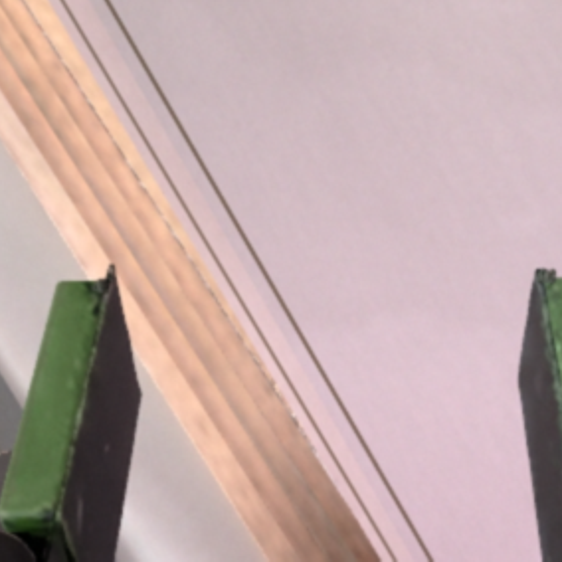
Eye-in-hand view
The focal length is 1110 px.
Tell me if the tool tip is pointed at point (541, 208) with no more than 50 mm of miss.
Answer:
Nope.
Tell me if the tool tip is pointed at point (539, 26) with no more than 20 mm of miss.
Answer:
Nope.
After going 200 mm forward, am I still short of point (539, 26)?
Answer:
Nope.
Suppose you drive the end effector forward by 180 mm. Would you still come up short of point (541, 208)?
Answer:
Nope.
